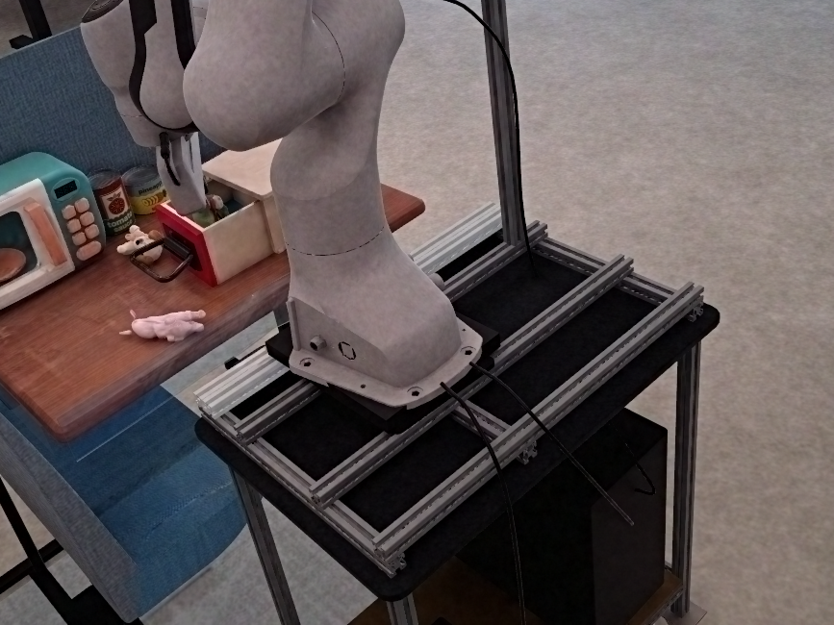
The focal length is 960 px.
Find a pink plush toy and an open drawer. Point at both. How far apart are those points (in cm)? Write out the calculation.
Pink plush toy: pixel (173, 326), depth ≈ 117.0 cm
Open drawer: pixel (206, 253), depth ≈ 123.3 cm
Offset in the image plane ≈ 9.4 cm
Depth offset = 123.3 − 117.0 = 6.3 cm
Total distance = √(offset in the image plane² + depth offset²) = √(9.4² + 6.3²) = 11.3 cm
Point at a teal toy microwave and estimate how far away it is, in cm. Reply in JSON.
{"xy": [3, 244], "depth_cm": 127.2}
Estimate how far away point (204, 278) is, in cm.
126.7
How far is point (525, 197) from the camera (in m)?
2.553
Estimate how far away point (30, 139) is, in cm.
136.5
